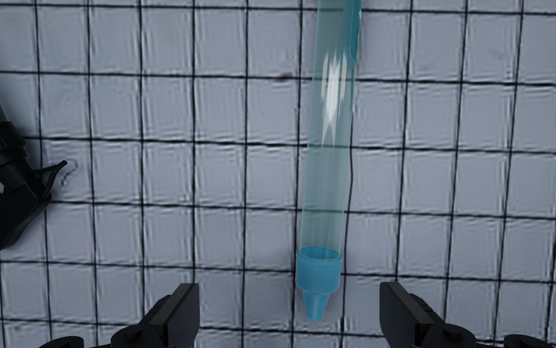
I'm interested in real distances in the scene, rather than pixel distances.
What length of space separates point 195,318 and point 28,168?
0.613ft

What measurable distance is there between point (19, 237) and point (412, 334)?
28.2cm

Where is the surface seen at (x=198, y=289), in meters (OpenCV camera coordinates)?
(-0.035, 0.051, 0.140)

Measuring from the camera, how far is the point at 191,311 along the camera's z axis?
0.423ft

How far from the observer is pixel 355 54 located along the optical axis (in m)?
0.209

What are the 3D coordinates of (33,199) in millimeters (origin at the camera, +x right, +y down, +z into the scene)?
(-174, 18, 227)

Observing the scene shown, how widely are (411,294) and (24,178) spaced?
25.8 centimetres

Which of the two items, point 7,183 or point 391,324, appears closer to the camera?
point 391,324

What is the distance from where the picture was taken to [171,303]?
0.118 meters

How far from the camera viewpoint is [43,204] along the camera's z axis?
235 millimetres

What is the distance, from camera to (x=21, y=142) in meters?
0.229

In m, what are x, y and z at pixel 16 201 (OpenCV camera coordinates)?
(-0.188, 0.020, 0.229)

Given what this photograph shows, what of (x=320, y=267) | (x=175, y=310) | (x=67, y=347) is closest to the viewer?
(x=67, y=347)

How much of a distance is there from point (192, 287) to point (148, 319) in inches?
0.85

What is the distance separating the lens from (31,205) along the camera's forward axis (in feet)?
0.749

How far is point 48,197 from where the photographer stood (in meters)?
0.236

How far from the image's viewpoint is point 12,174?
22.3 centimetres

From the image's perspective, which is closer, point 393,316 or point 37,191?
point 393,316

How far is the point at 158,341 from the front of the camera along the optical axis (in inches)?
3.63

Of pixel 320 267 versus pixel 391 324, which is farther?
pixel 320 267

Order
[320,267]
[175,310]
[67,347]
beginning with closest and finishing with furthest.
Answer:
1. [67,347]
2. [175,310]
3. [320,267]

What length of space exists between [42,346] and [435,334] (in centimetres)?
11.3

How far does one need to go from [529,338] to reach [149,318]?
0.392ft
